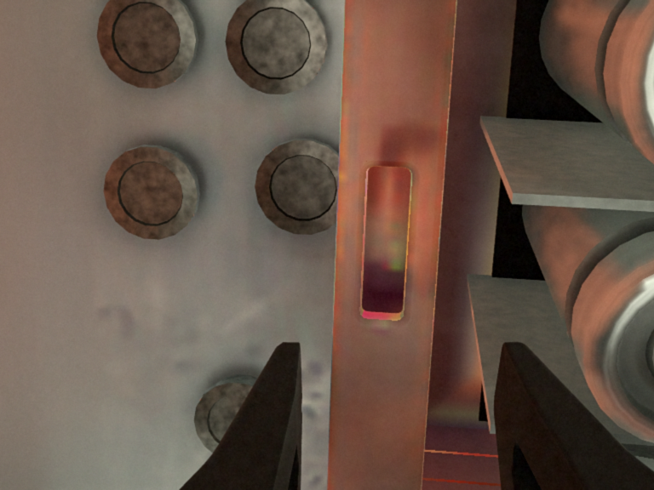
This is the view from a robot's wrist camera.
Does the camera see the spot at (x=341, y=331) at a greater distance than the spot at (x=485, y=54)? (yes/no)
no

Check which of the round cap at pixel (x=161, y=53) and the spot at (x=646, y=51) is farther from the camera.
the round cap at pixel (x=161, y=53)

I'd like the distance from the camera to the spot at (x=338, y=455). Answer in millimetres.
134 millimeters

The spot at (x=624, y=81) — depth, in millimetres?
120 millimeters

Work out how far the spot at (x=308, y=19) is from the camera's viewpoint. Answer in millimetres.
207 millimeters

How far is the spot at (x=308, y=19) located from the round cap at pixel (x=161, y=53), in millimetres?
36 millimeters

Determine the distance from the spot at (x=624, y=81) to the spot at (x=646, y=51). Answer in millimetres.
5 millimeters

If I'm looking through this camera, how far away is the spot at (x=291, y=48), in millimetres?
210 millimeters

